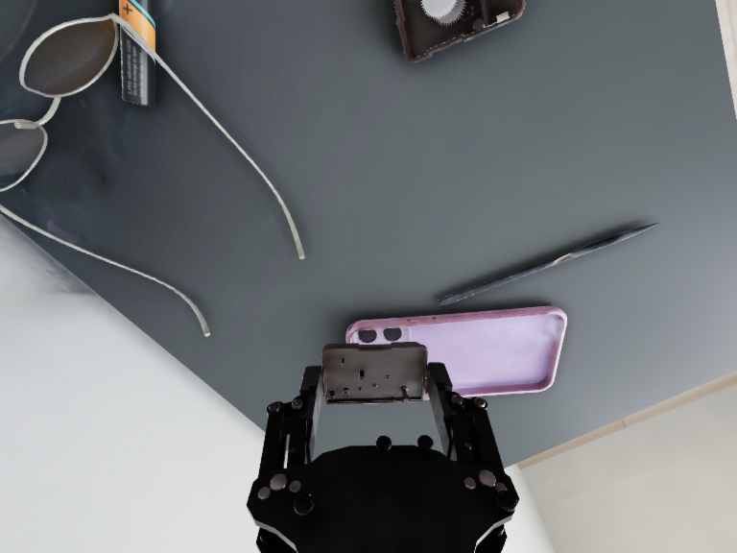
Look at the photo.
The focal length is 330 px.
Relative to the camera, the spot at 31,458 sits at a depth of 0.17 m.
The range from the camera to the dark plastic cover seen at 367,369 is 0.18 m.
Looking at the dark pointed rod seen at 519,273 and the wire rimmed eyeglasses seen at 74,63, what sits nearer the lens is the wire rimmed eyeglasses.
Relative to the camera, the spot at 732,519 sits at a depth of 0.98 m.
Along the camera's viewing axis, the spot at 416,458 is 0.12 m out.
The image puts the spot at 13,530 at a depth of 0.16 m.
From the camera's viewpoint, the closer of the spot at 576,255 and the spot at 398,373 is the spot at 398,373.
